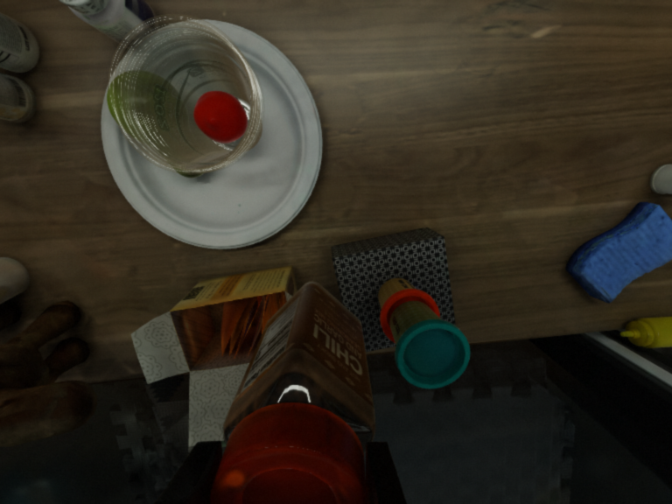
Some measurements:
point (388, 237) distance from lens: 35.0 centimeters
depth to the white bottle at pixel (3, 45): 27.8 centimeters
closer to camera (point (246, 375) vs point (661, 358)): Point (246, 375)
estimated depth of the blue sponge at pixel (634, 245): 36.0 centimeters
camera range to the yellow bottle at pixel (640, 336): 39.0 centimeters
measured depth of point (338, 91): 33.3 centimeters
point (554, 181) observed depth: 36.6 centimeters
